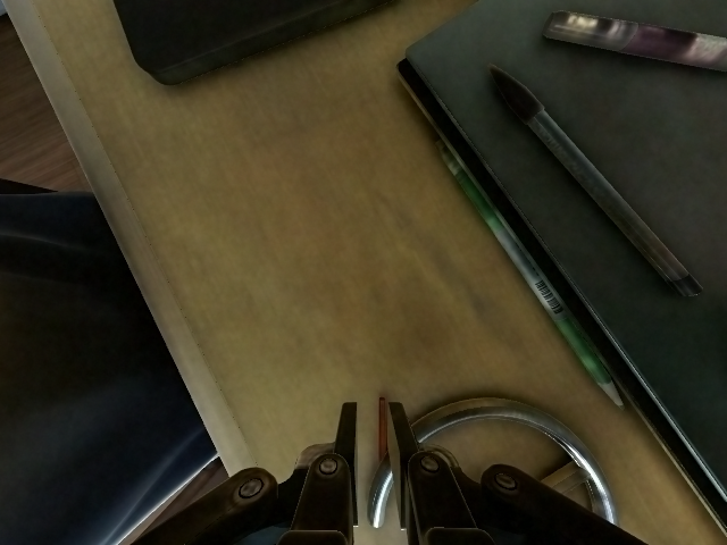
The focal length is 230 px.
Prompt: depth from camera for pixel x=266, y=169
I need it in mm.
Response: 138 mm

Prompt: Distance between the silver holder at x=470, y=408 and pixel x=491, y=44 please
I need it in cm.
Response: 19.3 cm

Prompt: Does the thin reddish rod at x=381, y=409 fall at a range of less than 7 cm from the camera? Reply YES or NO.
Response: NO

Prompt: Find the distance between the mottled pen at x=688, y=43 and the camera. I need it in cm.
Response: 11.0 cm

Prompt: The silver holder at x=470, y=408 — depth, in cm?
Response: 12.3 cm

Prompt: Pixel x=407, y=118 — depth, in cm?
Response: 13.9 cm

